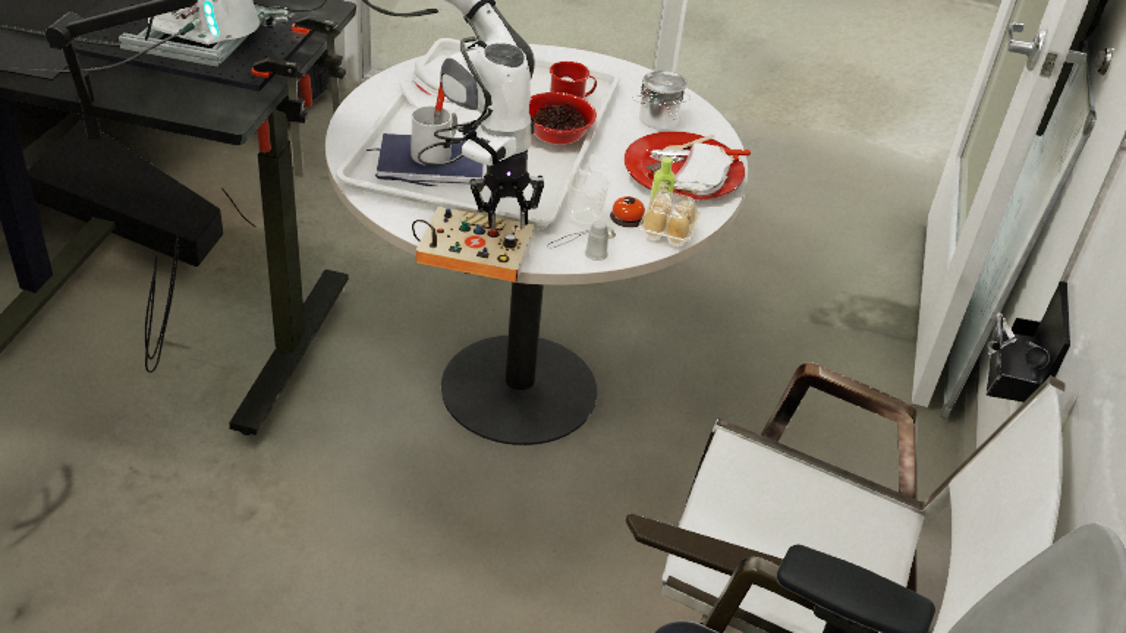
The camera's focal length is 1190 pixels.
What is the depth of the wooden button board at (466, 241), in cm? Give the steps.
Physical size ≈ 20.0 cm
Edges: (423, 234), (527, 253)
Size in pixels = √((527 − 423)² + (253 − 234)²) = 106 px
Distance = focal length × physical size ÷ size in pixels = 1190 × 20.0 ÷ 106 = 224.5 cm
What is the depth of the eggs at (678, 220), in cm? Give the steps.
Physical size ≈ 11.0 cm
Edges: (645, 212), (697, 225)
Size in pixels = √((697 − 645)² + (225 − 212)²) = 54 px
Distance = focal length × physical size ÷ size in pixels = 1190 × 11.0 ÷ 54 = 242.4 cm
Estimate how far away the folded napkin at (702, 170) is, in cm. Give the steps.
Physical size ≈ 9.5 cm
Edges: (684, 163), (725, 179)
Size in pixels = √((725 − 684)² + (179 − 163)²) = 44 px
Distance = focal length × physical size ÷ size in pixels = 1190 × 9.5 ÷ 44 = 256.9 cm
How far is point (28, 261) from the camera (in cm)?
299.1
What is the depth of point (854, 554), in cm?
223.8
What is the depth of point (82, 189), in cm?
338.3
